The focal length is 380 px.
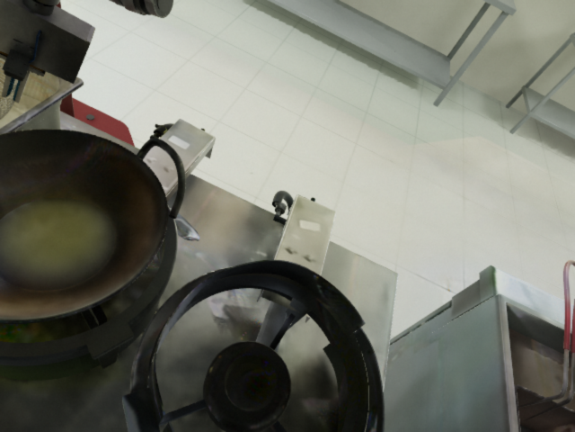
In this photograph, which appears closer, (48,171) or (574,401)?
(48,171)

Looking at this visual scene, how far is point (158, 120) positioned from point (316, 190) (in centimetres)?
92.6

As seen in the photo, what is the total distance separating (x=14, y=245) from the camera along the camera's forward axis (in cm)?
49.4

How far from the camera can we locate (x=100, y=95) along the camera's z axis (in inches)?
78.87

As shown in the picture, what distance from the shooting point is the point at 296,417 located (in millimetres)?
591

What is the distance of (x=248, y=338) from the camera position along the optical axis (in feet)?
2.096

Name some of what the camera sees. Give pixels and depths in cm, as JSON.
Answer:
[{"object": "gas stove", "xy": [294, 292], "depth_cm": 58.8}, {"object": "wok", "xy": [107, 237], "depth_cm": 54.2}]

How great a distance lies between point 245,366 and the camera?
0.550 metres

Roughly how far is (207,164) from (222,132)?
270mm

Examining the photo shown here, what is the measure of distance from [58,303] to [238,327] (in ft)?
0.925

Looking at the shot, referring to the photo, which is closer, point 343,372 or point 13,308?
point 13,308

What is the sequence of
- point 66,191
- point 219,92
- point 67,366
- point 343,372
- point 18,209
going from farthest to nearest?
1. point 219,92
2. point 343,372
3. point 66,191
4. point 18,209
5. point 67,366

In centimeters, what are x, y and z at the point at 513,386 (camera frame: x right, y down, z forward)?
(41.1, 31.0, 69.7)

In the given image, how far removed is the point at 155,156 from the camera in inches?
28.24

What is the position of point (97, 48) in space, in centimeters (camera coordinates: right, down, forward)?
(-110.0, -97.0, 221.8)

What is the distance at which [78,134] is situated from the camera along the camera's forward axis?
546 mm

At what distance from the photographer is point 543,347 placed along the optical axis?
0.874 meters

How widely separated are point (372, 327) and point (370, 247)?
1.295 m
